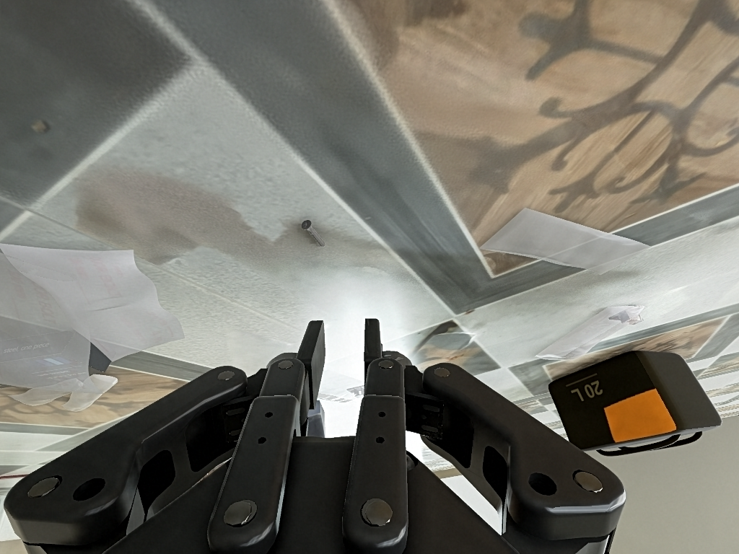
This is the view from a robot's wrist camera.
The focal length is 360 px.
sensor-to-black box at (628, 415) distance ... 54.7 centimeters
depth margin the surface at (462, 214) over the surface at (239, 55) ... 9.5 centimeters
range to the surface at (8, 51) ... 12.1 centimeters
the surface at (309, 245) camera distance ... 23.3 centimeters
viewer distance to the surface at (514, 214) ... 23.5 centimeters
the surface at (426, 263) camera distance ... 27.1 centimeters
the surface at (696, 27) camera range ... 14.7 centimeters
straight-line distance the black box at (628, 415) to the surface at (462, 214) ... 53.1 centimeters
